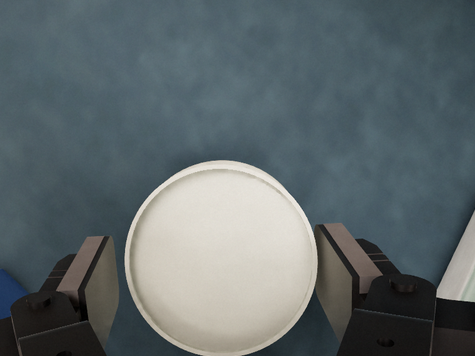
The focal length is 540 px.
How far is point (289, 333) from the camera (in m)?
0.239
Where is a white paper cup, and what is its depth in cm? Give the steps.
Location: (213, 289)
Edges: (152, 192), (290, 329)
Size in the image = √((290 - 152)² + (329 - 192)²) = 194 px
True size ≈ 5.3 cm
Depth = focal length · true size / size in the image = 540 · 5.3 / 194 = 14.8 cm
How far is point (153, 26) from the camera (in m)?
0.253
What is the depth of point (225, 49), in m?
0.249
